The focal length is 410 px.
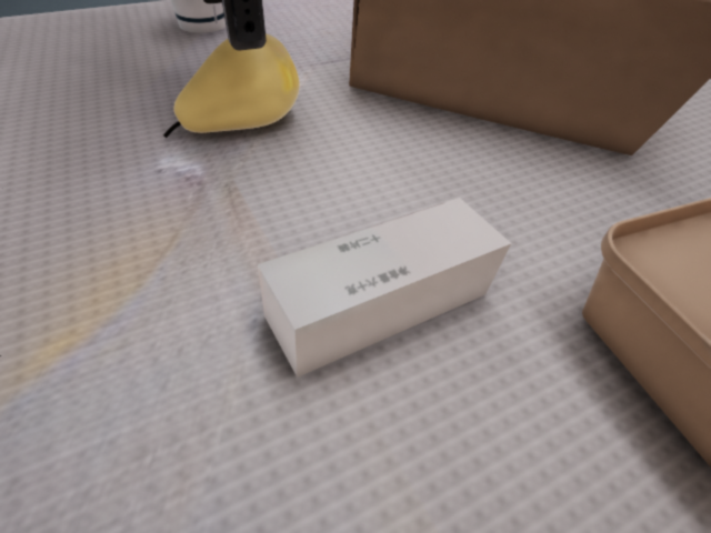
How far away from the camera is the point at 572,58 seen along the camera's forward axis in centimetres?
28.4

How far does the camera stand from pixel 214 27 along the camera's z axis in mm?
444

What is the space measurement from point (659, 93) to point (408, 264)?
23.6 centimetres

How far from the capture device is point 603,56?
0.903 ft

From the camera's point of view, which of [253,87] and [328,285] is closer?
[328,285]

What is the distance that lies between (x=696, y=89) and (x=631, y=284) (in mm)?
191

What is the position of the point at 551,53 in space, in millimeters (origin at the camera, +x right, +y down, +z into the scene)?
(136, -148, 286)

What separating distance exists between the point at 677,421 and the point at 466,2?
275 mm

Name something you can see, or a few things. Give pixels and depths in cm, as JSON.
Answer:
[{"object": "yellow fruit", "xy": [250, 83], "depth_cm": 28.5}]

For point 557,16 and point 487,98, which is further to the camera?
point 487,98

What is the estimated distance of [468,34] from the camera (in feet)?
0.979

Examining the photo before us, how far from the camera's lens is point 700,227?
20.1cm

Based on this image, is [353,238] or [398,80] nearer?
[353,238]

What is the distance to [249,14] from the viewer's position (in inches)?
9.34

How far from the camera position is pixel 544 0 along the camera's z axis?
26.2 cm

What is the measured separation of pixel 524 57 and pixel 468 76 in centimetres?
4.3

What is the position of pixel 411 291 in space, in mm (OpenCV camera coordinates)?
(25, 11, 183)

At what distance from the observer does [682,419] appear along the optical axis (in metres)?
0.174
